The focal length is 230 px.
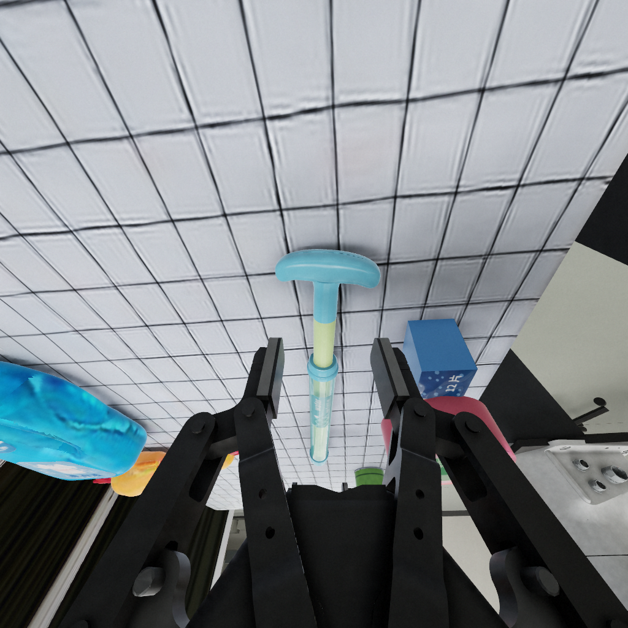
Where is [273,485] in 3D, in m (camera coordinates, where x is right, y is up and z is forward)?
(-0.012, -0.052, 0.069)

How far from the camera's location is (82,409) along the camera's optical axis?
0.284 meters

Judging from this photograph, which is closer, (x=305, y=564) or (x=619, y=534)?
(x=305, y=564)

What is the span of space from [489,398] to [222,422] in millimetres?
606

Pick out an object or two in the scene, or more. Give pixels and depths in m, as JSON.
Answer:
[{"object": "blue bottle", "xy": [75, 419], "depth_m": 0.276}]

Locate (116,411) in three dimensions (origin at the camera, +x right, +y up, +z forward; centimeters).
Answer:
(-29.1, -14.3, 33.3)

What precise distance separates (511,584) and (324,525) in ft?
0.174

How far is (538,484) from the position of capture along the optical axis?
405 millimetres

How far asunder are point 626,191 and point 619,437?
1.477ft

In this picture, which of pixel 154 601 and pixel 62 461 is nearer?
pixel 154 601

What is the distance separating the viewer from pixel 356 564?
0.061 meters

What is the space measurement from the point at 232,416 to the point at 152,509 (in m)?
0.034

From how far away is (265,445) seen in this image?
0.082 metres

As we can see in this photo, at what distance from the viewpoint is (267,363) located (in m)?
0.111

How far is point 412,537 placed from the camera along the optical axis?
0.060 m

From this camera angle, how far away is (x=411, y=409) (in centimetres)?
9.2

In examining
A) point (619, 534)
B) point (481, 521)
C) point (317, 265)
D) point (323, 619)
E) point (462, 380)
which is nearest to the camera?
point (323, 619)

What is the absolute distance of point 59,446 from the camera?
289 mm
